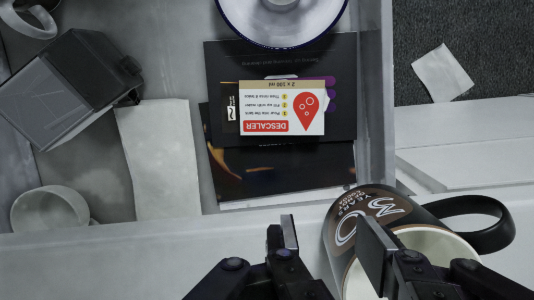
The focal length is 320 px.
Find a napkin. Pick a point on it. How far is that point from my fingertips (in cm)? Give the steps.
Where the fingertips would meet: pixel (323, 232), depth ≈ 16.6 cm
Napkin: pixel (455, 79), depth ≈ 112.1 cm
Forward = object depth - fingertip depth = 112.1 - 16.6 = 95.5 cm
Right of the fingertips ≈ 62.8 cm
Down from the fingertips ≈ -28.7 cm
Total distance = √(forward² + right² + down²) = √(95.5² + 62.8² + (-28.7)²) = 117.8 cm
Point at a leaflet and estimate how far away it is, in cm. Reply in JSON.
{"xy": [311, 166], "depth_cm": 47.4}
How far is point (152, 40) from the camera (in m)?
0.443
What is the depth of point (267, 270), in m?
0.118
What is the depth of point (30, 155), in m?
0.477
